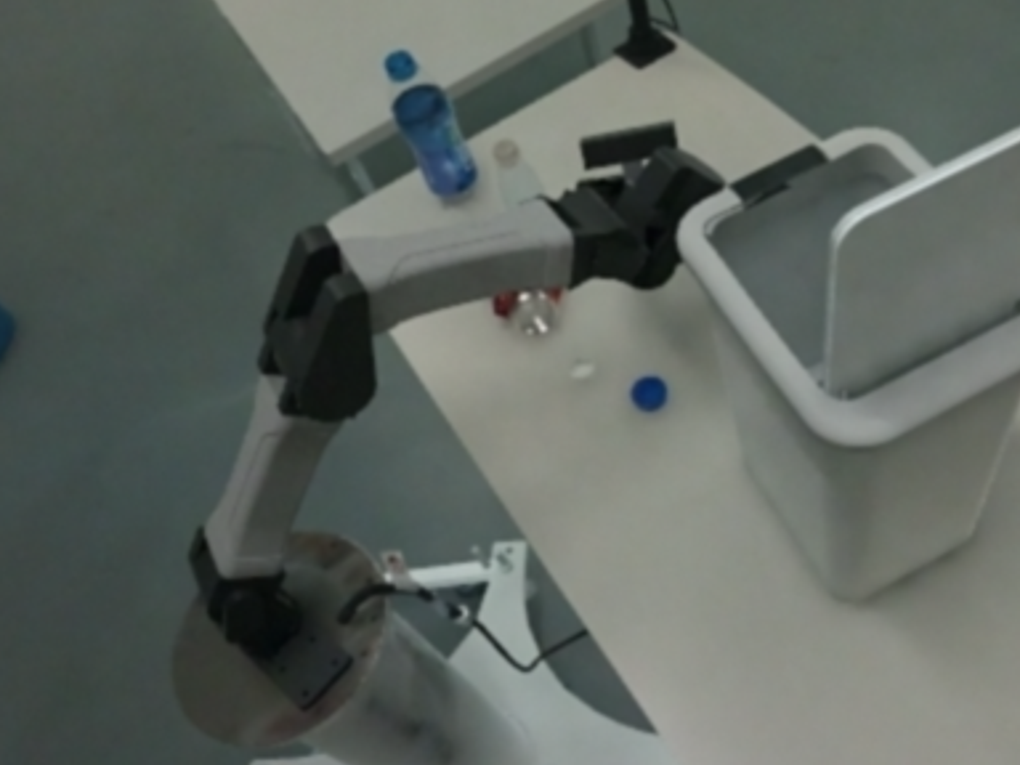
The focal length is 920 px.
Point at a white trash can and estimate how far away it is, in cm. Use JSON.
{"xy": [840, 370], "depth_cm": 57.3}
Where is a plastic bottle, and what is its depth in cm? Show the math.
Pixel: (405, 94)
Edges: (393, 53), (467, 201)
Apparent span = √((467 − 393)² + (201 − 53)²) = 165 px
Physical span ≈ 20.5 cm
Distance = focal length × physical span ÷ apparent span = 920 × 20.5 ÷ 165 = 114.3 cm
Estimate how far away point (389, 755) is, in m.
1.107
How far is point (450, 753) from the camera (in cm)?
120.5
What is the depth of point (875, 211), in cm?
45.2
